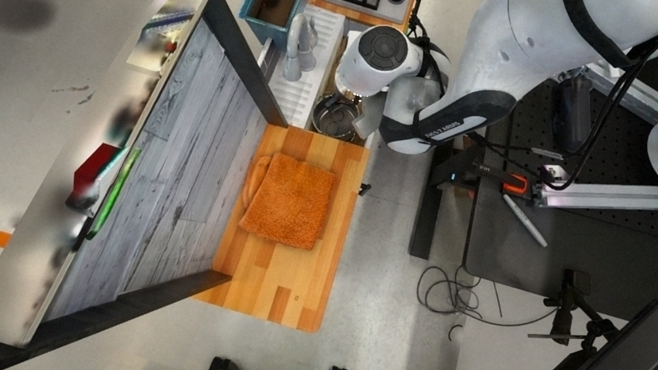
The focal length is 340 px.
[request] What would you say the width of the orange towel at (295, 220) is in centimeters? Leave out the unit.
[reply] 19.2
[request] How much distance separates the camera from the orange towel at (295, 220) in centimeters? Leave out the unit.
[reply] 70.2
